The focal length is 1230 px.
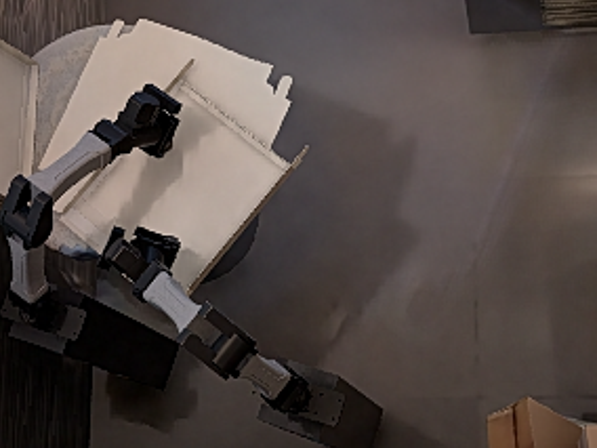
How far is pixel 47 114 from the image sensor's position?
2.90 metres

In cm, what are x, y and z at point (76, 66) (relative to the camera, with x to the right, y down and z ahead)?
(-52.9, -37.6, 291.3)

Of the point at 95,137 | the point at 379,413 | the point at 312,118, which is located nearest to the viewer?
the point at 95,137

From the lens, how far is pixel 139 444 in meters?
3.48

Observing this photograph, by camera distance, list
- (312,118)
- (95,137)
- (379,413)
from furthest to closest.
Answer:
(312,118)
(379,413)
(95,137)

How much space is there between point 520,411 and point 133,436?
44.35 inches

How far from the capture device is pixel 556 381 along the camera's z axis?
3.30m

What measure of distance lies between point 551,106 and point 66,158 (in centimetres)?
157.0

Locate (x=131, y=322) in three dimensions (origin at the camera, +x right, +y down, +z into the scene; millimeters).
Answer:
(-421, 248, 3107)

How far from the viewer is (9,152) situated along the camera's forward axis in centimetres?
283.3

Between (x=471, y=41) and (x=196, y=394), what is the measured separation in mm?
1287

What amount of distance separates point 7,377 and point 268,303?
2.691ft

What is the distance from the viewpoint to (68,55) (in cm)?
292.2

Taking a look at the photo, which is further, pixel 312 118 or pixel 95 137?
pixel 312 118

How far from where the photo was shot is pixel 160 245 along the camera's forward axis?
101.76 inches

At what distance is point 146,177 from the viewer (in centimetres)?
280.4

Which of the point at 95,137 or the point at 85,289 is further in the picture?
the point at 85,289

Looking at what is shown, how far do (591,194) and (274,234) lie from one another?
89.7 cm

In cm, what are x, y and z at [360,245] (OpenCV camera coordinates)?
(17.5, 5.9, 348.9)

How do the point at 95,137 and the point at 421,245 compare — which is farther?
the point at 421,245

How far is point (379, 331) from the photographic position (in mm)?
3422

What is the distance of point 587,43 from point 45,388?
5.844 feet

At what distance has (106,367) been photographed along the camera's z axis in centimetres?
302.8
